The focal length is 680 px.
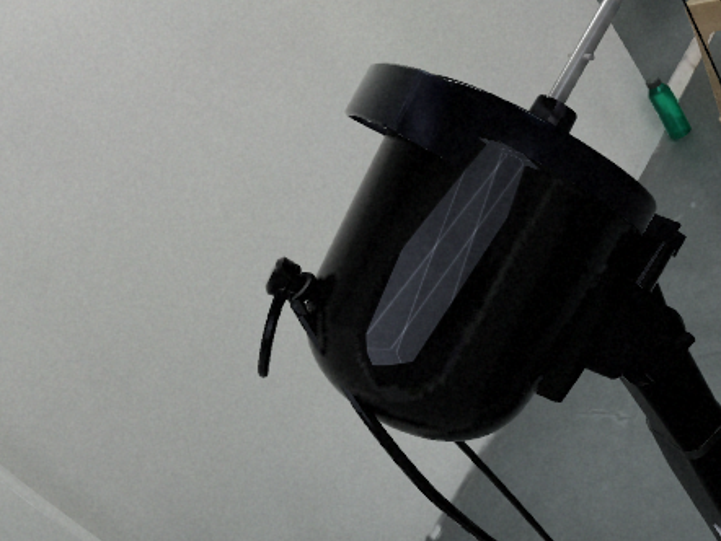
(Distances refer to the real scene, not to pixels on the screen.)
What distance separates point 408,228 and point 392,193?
0.017m

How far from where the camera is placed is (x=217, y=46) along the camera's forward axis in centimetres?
147.7

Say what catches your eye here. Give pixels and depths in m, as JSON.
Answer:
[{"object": "black stand fan", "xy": [459, 297], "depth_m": 0.232}]

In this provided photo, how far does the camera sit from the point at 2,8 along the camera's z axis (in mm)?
1209

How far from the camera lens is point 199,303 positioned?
1405 mm

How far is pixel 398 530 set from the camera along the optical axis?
161.8cm

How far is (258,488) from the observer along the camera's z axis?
142.9 centimetres

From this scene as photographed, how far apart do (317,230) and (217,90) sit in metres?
0.400

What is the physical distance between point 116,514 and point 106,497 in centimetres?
4.0

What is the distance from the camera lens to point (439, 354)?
0.236 meters

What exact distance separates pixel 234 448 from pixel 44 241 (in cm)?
58.9

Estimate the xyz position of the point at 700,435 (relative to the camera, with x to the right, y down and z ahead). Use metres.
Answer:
(0.177, 0.084, 0.314)

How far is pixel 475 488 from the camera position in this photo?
5.651ft

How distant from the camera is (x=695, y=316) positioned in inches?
64.06

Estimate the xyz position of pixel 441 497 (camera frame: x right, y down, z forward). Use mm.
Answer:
(32, 92, 260)
